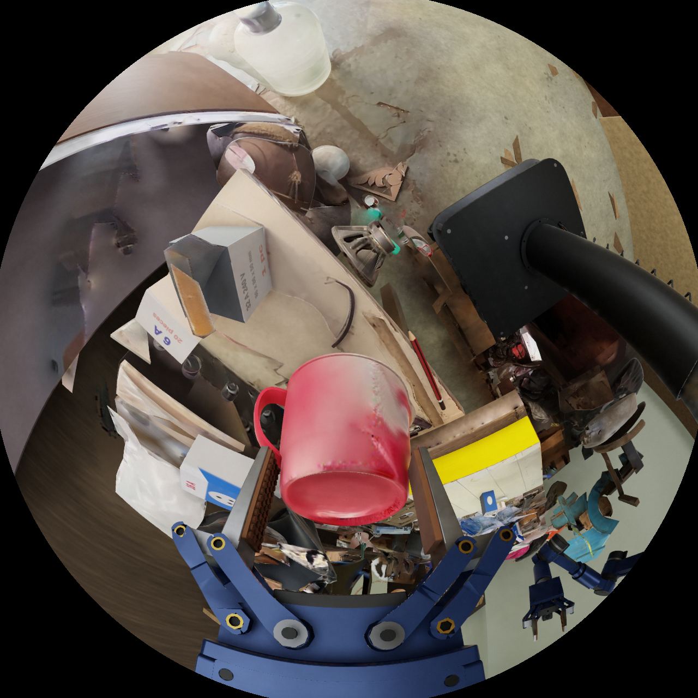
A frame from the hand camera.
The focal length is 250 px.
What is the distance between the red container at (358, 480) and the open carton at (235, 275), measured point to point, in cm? approximately 16.6 cm
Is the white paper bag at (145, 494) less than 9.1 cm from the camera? no
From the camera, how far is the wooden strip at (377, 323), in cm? approximately 27.6 cm
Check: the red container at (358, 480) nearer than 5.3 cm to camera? no
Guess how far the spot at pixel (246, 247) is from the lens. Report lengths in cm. approximately 18.6 cm
